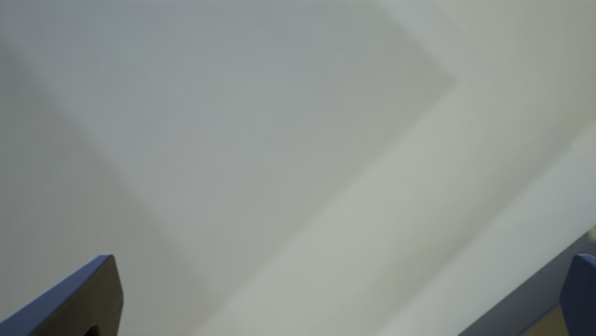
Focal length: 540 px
Prompt: Work out which of the surface at (79, 316) and the surface at (503, 322) is closer to the camera. Reply in plain English.
Response: Looks like the surface at (79, 316).

Prompt: Which object, the surface at (592, 304) or the surface at (528, 279), has more distance to the camera? Reply in plain English.
Response: I'd go with the surface at (528, 279).

Prompt: Say the depth of the surface at (18, 325). Reply in plain English.
Response: The surface at (18, 325) sits about 84 mm away.

Prompt: What depth would a depth sensor at the camera report for the surface at (1, 332)? Reply in plain English.
Response: Roughly 82 mm.

